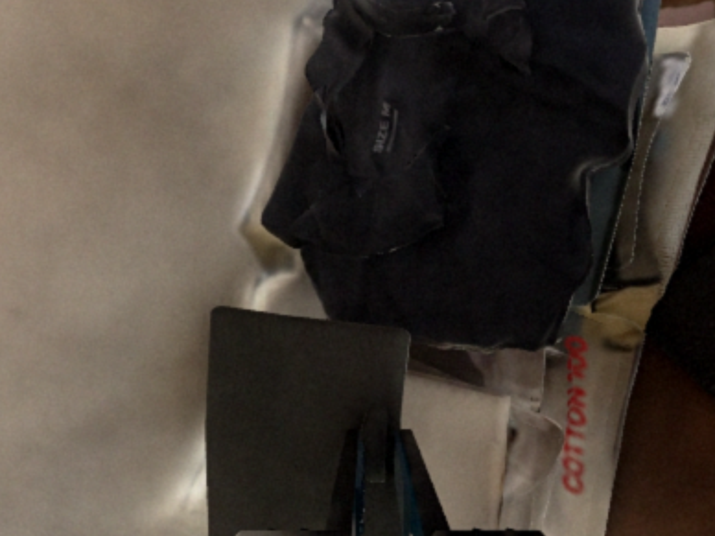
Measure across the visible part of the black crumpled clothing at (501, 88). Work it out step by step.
Physical size ≈ 18.7 cm
Edges: (322, 36), (637, 128)
Size in the image = √((637 - 322)² + (128 - 36)²) = 328 px
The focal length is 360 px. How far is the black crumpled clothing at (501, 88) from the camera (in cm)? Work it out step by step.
Distance = focal length · physical size / size in the image = 360 · 18.7 / 328 = 20.5 cm
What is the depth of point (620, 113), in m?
0.166
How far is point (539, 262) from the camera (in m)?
0.205
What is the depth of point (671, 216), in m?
0.272
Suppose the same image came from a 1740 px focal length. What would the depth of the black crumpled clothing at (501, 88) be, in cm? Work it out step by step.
Distance = focal length · physical size / size in the image = 1740 · 18.7 / 328 = 99.2 cm
